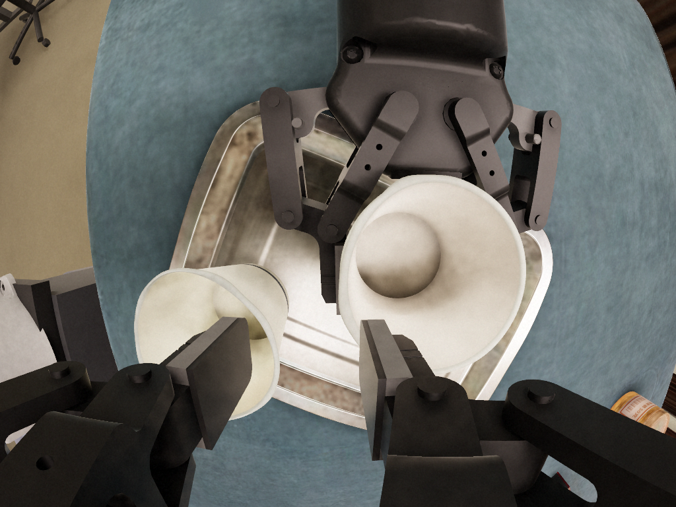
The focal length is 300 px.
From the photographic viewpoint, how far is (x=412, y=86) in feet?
0.342

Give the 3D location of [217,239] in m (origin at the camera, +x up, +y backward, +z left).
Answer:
(0.010, -0.199, 0.084)

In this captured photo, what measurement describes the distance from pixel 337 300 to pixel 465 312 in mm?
62

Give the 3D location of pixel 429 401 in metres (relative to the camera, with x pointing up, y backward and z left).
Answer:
(-0.023, -0.042, -0.014)

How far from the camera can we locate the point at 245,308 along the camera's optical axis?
19.8 centimetres

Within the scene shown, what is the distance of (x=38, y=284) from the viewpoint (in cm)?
19.2

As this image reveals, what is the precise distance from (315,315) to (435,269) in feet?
0.285

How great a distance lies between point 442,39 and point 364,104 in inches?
1.58

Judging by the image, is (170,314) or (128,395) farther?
(170,314)

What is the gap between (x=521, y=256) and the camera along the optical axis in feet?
0.333

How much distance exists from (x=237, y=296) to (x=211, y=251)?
0.332ft

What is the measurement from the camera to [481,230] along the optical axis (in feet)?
0.404

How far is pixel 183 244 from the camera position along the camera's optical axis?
183 millimetres

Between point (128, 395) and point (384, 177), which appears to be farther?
point (384, 177)

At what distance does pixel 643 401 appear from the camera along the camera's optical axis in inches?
7.56

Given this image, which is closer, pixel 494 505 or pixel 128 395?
pixel 494 505

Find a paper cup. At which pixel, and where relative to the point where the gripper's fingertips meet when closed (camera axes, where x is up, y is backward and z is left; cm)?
(400, 274), offset (1.7, -10.1, -4.9)

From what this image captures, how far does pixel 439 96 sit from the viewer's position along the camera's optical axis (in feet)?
0.346
